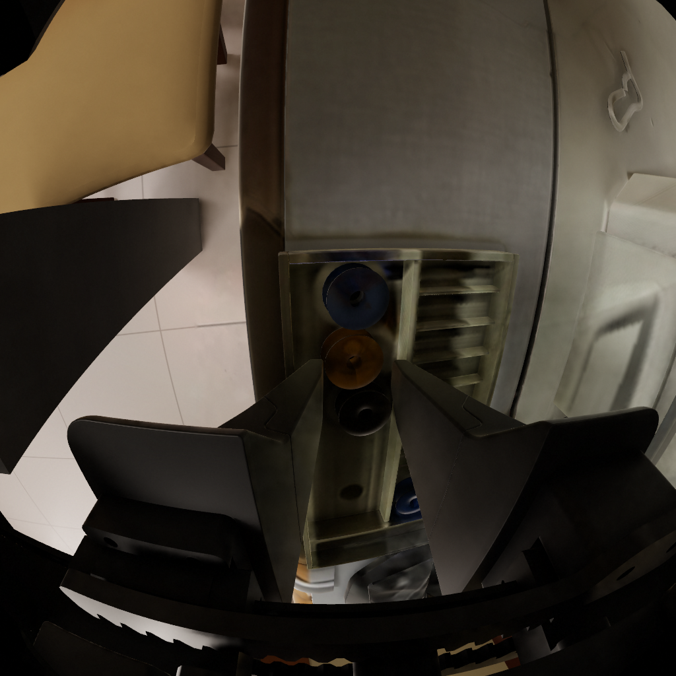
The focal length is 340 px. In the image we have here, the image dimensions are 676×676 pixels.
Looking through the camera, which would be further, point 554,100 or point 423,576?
point 423,576

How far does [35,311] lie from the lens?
16.6 cm

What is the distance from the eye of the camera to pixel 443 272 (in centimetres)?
12.0

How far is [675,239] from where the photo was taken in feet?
0.292

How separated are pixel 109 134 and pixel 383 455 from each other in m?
0.419

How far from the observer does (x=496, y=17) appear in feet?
0.273

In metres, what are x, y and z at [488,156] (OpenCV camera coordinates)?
(0.058, -0.070, 0.109)

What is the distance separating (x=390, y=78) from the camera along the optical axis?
0.091 metres

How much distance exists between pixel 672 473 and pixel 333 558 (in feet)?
0.611

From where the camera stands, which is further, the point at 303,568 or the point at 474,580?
the point at 303,568

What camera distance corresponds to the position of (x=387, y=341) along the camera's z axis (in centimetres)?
12.7

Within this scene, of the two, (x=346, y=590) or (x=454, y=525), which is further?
(x=346, y=590)

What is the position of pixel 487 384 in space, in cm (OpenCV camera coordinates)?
(6.4, 2.0, 13.5)

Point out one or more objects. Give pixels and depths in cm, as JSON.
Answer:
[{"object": "black bobbin", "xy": [370, 413], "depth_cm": 13.0}, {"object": "blue bobbin", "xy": [332, 296], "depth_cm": 10.5}, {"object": "orange bobbin", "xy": [364, 364], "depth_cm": 11.8}, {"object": "bent white strand", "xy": [613, 98], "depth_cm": 9.9}]

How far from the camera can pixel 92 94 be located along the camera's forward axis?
24.0 cm

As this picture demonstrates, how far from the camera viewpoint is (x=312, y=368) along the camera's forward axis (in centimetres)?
9.8

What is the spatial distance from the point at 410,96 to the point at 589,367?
0.155 metres

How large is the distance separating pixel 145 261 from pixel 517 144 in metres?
0.445
